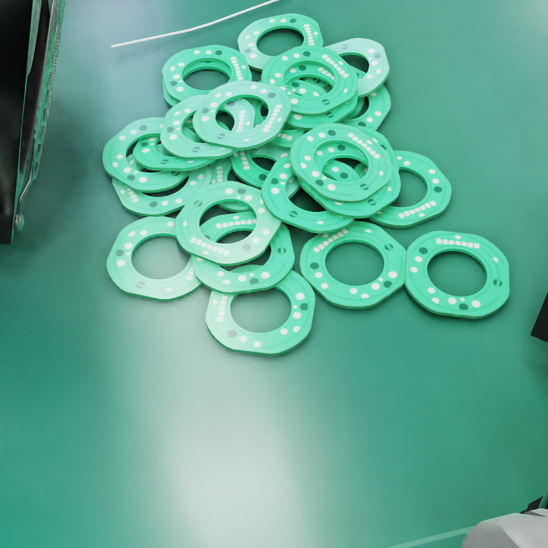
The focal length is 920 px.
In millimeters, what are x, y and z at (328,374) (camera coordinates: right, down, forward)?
(20, 36, 333)

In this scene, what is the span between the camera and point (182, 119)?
40.0 cm

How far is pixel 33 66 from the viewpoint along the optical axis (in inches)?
15.34

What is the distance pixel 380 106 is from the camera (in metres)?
0.414

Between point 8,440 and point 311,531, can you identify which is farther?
point 8,440

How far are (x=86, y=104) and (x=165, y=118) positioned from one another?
4.6cm

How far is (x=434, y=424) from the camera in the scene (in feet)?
1.048

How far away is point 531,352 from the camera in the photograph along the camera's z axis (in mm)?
337

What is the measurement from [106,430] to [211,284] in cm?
6.9

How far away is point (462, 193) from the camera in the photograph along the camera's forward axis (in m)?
0.386

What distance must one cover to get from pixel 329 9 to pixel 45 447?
0.874 feet

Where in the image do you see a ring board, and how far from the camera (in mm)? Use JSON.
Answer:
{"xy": [316, 37], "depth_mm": 441}

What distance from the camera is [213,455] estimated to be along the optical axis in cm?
31.4

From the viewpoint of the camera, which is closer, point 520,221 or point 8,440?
point 8,440

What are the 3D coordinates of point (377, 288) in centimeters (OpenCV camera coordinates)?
(4.0, 0.6, 35.2)

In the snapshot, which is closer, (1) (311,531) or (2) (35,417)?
(1) (311,531)

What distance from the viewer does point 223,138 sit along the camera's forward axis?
0.385m

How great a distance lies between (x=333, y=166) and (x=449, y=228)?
0.055 meters
